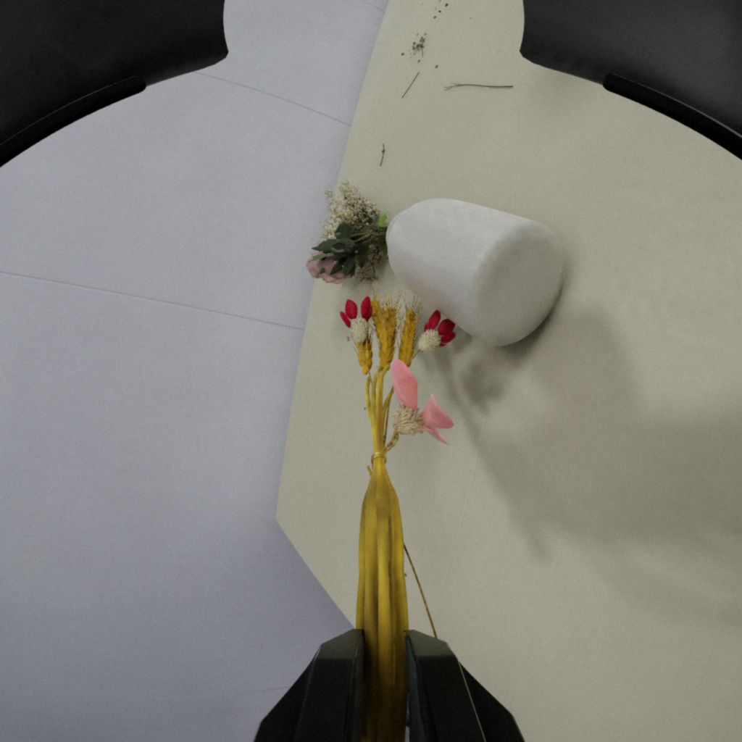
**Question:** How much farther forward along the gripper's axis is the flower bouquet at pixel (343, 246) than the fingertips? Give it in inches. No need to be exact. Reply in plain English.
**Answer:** Along the tool axis, the flower bouquet at pixel (343, 246) sits beyond the tool tip by 10 in.

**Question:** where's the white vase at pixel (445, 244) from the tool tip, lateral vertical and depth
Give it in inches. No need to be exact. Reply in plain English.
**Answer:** The displacement from the fingertips to the white vase at pixel (445, 244) in the end-effector frame is 1 in to the right, 6 in up and 4 in forward.

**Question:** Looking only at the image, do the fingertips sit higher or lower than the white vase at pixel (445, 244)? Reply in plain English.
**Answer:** In the image, the fingertips appear lower than the white vase at pixel (445, 244).

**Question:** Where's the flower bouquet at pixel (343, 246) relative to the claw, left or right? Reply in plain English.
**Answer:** From the hand's current position, the flower bouquet at pixel (343, 246) is to the left.

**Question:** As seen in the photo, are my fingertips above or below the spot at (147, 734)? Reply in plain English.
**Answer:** In the photo, the fingertips are above the spot at (147, 734).

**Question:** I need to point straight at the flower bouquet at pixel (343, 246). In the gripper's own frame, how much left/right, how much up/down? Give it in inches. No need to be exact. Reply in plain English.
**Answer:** The sideways and vertical offset from the gripper's axis to the flower bouquet at pixel (343, 246) is 1 in to the left and 8 in up.

